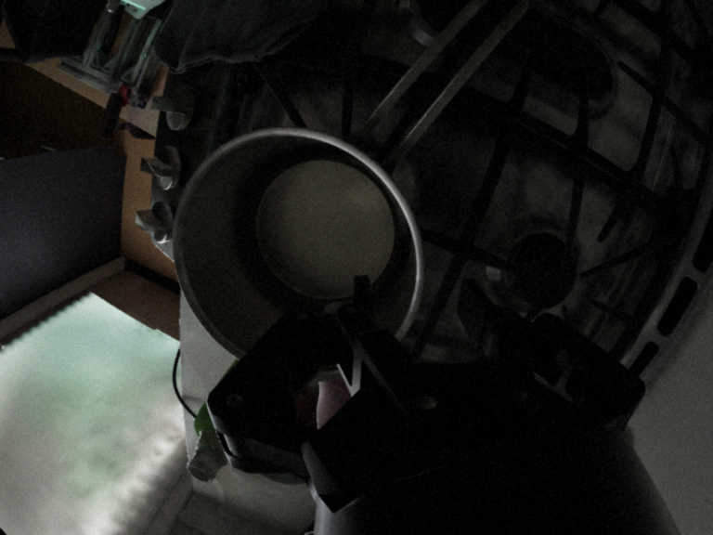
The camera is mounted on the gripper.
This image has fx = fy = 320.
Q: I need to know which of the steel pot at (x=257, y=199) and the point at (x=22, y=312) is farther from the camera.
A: Seen from the camera, of the steel pot at (x=257, y=199) and the point at (x=22, y=312) the further one is the point at (x=22, y=312).
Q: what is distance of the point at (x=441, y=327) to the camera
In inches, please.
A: From where the picture was taken, the point at (x=441, y=327) is about 14.7 in away.
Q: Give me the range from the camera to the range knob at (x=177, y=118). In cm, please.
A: In this image, the depth of the range knob at (x=177, y=118) is roughly 28.0 cm.
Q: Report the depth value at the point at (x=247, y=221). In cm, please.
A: The distance from the camera to the point at (x=247, y=221) is 28.7 cm.
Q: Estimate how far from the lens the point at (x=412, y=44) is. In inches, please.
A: The depth of the point at (x=412, y=44) is 11.0 in.
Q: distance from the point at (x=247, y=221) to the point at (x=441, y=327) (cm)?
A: Going straight from the point at (x=247, y=221) to the point at (x=441, y=327) covers 25.2 cm.
